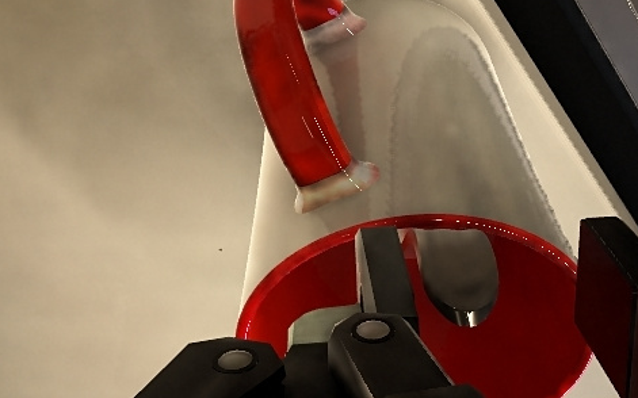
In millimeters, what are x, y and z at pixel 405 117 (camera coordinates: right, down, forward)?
(22, -21, 230)

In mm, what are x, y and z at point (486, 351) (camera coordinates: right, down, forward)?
(49, 44, 266)

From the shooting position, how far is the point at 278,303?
261 mm

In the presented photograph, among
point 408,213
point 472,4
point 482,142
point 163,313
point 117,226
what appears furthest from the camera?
point 163,313

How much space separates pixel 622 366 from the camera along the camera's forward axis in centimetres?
14.5

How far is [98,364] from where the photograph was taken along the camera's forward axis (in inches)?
15.79

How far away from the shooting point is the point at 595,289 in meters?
0.16

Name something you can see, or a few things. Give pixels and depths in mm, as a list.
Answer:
- silver spoon (466,263): 162 mm

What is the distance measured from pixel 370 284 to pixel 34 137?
0.21 metres

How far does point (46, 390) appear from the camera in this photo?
0.41 metres

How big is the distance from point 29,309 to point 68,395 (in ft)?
0.19

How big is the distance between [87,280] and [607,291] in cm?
25.8

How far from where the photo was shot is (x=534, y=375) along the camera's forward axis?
0.25 m

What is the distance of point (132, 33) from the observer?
0.29 meters

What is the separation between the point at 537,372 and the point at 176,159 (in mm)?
148

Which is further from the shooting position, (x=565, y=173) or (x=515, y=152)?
(x=565, y=173)

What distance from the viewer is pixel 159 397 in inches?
4.24

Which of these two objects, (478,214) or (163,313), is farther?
(163,313)
